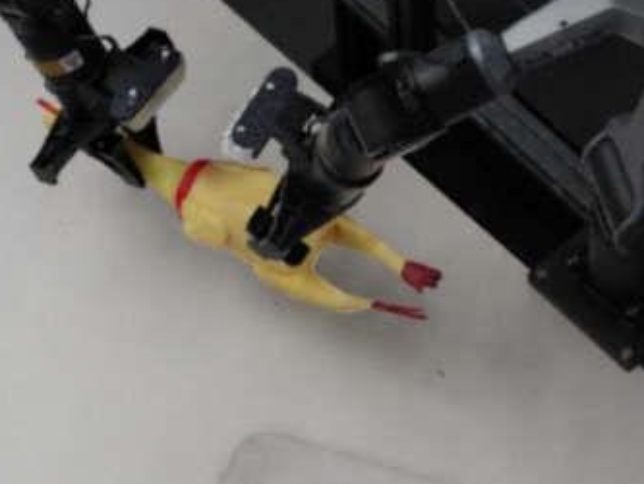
Calculate the distance from pixel (x=556, y=262) to pixel (x=325, y=208). [meters] Just the number. 0.3
Give me the range from the camera to pixel (x=47, y=190). [meters] Just the number. 4.7
the depth at pixel (x=175, y=304)? [meters] Just the number. 4.6
What depth would a depth sensor at the camera report for pixel (x=325, y=208)? [meters] Just the number. 4.4
distance from pixel (x=47, y=190) to pixel (x=639, y=347)? [meters] Just the number. 0.5
What distance separates pixel (x=175, y=304) from pixel (x=385, y=227)? [meters] Just the number. 0.2
